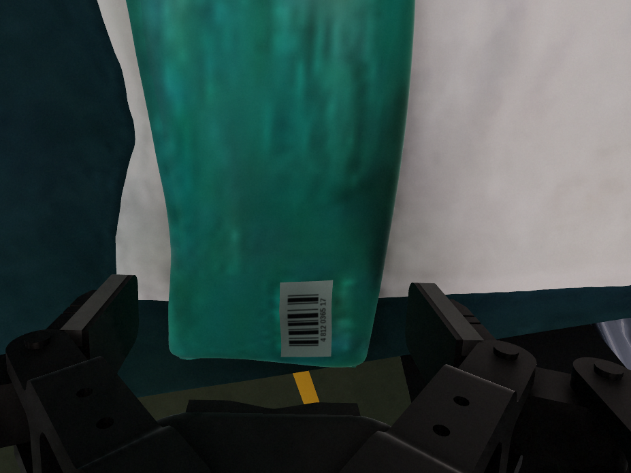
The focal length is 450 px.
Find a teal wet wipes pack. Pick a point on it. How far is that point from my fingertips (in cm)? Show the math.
Where the fingertips would meet: pixel (273, 299), depth ≈ 14.9 cm
Teal wet wipes pack: pixel (235, 50), depth ≈ 13.9 cm
Ahead = object depth - fingertip depth = 13.9 - 14.9 = -1.0 cm
Right of the fingertips ≈ -1.1 cm
Down from the fingertips ≈ -7.9 cm
Total distance = √(ahead² + right² + down²) = √((-1.0)² + (-1.1)² + (-7.9)²) = 8.0 cm
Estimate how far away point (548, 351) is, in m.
0.323
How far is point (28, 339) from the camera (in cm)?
9.5
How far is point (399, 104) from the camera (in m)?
0.148
